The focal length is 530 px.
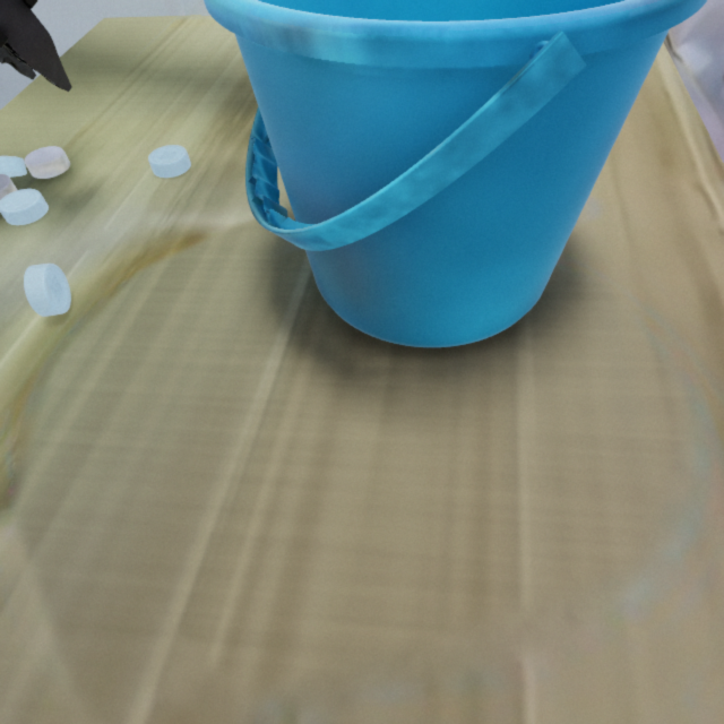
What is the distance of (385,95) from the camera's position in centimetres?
18.0

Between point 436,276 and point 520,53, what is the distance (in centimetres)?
10.8

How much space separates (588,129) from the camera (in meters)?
0.205

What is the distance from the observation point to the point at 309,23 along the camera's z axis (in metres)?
0.164

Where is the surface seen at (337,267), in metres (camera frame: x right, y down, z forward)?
(-0.013, -0.049, 0.276)

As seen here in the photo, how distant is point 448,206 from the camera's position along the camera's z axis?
0.216 m

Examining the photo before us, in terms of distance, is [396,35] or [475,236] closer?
[396,35]

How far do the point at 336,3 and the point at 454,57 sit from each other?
187 millimetres

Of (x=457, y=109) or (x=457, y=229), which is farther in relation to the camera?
(x=457, y=229)

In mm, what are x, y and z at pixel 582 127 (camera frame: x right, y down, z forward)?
(84, -90, 201)

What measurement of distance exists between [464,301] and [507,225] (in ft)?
0.163

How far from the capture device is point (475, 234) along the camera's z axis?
0.230 meters

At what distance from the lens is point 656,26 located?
0.170m

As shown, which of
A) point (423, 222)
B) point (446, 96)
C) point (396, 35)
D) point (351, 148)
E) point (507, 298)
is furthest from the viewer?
point (507, 298)

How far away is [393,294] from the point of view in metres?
0.269

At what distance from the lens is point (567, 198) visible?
0.236m
